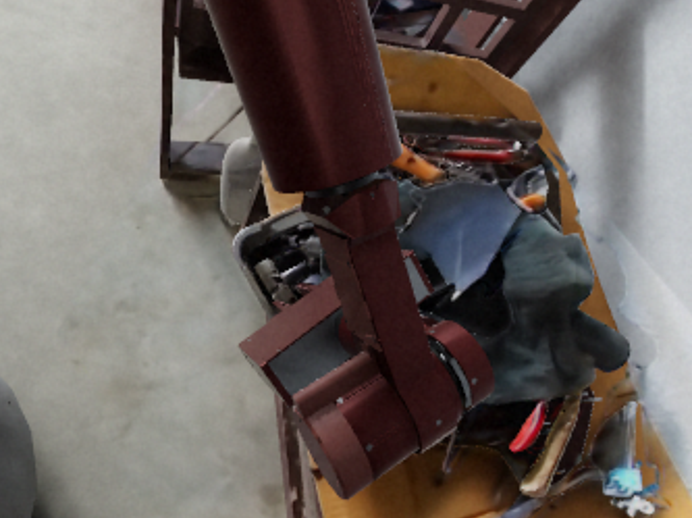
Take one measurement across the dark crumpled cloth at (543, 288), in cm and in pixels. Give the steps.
Actual size ≈ 25.2 cm
Endpoints: (535, 214), (556, 399)
Size in pixels = √((556 - 535)² + (399 - 214)²) = 186 px
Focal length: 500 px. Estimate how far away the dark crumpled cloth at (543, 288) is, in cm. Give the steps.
Depth = focal length × actual size / size in pixels = 500 × 25.2 / 186 = 67.7 cm
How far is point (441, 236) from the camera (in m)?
0.625
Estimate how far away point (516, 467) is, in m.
0.621
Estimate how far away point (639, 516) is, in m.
0.660
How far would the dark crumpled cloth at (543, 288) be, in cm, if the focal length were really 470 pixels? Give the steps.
Depth = focal length × actual size / size in pixels = 470 × 25.2 / 186 = 63.7 cm
